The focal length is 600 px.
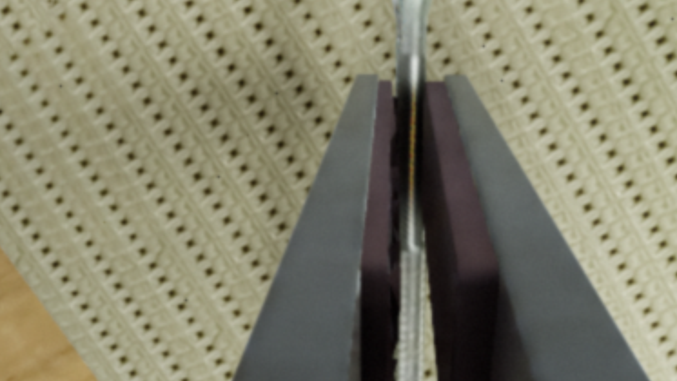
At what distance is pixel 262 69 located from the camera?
130 millimetres

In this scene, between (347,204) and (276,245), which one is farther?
(276,245)

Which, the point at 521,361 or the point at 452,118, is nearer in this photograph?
the point at 521,361

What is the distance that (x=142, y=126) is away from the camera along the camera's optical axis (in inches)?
5.29

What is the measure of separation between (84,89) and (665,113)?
0.125 metres

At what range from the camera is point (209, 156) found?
0.441ft

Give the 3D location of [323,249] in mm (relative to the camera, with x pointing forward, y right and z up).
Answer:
(45, -1, -4)

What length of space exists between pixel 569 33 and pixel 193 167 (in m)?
0.085

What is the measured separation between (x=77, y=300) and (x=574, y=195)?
0.115m

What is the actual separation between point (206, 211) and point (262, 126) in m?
0.023

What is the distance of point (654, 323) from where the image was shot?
133 millimetres

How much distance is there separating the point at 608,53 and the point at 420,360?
74 mm

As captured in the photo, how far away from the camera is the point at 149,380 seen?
146mm

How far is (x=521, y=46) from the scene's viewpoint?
124mm

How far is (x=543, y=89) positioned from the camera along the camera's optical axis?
12.5cm

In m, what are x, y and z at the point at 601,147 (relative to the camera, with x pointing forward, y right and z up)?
(0.127, 0.056, 0.009)

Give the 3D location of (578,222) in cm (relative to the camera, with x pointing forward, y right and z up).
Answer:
(13.0, 5.2, -0.7)

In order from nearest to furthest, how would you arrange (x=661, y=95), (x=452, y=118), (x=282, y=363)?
(x=282, y=363) → (x=452, y=118) → (x=661, y=95)

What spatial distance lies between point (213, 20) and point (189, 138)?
2.6cm

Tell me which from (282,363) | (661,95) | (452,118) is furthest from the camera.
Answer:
(661,95)

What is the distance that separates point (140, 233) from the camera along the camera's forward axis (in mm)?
139

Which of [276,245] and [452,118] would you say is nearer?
[452,118]

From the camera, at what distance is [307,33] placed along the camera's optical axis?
12.7 cm
